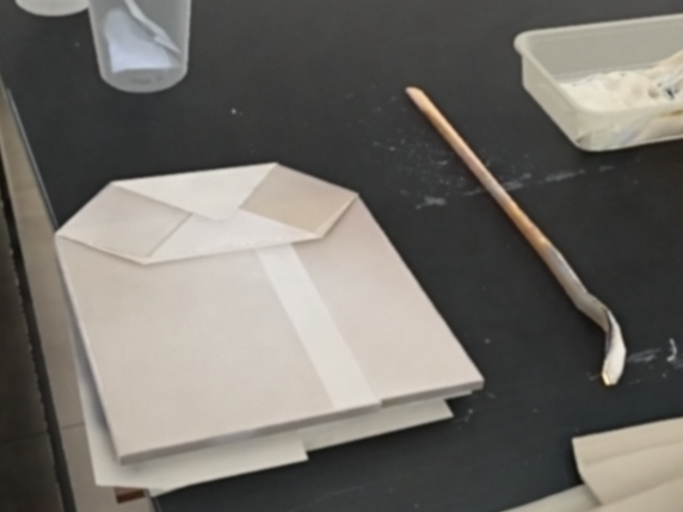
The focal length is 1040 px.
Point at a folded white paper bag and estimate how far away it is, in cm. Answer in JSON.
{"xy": [291, 341], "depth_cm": 50.3}
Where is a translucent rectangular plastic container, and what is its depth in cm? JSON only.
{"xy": [603, 61], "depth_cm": 78.0}
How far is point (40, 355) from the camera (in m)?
1.447
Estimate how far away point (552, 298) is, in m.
0.583
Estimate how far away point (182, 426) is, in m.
0.452
